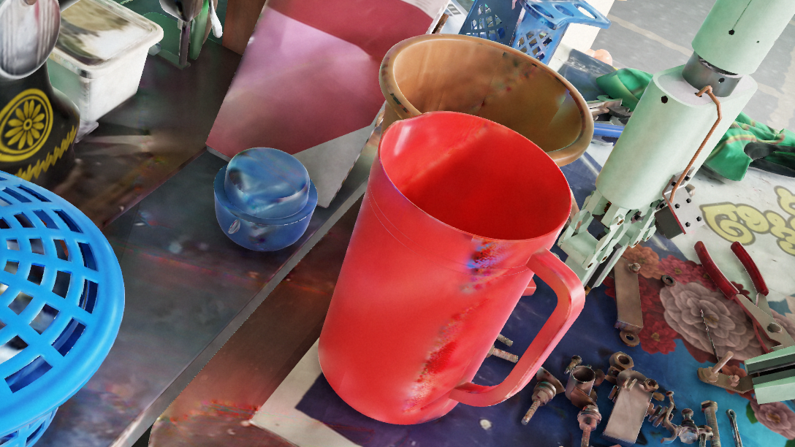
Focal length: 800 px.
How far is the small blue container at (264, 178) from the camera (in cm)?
66.2
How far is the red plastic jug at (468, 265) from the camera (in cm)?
54.8
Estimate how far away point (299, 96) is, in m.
0.75
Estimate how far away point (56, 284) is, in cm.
47.8
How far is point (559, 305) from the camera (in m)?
0.46
